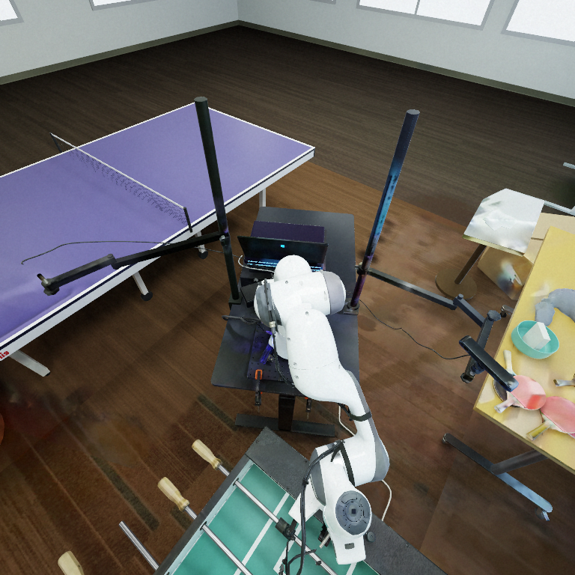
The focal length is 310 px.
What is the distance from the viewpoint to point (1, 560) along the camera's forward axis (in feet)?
5.003

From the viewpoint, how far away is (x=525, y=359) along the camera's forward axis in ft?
4.738

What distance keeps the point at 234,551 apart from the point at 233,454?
0.859 metres

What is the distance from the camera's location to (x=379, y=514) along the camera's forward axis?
168.1 cm

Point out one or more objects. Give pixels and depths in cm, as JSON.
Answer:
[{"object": "red paddle", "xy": [553, 409], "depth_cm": 127.9}, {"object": "foosball rod", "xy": [282, 527], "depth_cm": 97.7}]

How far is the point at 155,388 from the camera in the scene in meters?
2.080

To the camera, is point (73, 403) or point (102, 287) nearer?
point (102, 287)

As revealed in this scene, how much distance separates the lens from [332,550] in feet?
3.331

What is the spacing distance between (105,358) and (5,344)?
789mm

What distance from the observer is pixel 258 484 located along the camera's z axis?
1.127 metres

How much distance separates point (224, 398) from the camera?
2.049 meters

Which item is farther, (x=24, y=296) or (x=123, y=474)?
(x=123, y=474)

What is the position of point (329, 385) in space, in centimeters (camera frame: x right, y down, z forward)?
(8.5, 20.2, 64.8)

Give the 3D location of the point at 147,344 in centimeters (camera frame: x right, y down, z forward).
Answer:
(-101.8, 41.0, 228.3)

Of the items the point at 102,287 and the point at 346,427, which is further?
the point at 346,427

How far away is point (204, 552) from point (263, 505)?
0.767ft

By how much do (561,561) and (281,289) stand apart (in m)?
2.136

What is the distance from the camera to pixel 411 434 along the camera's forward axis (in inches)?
76.42
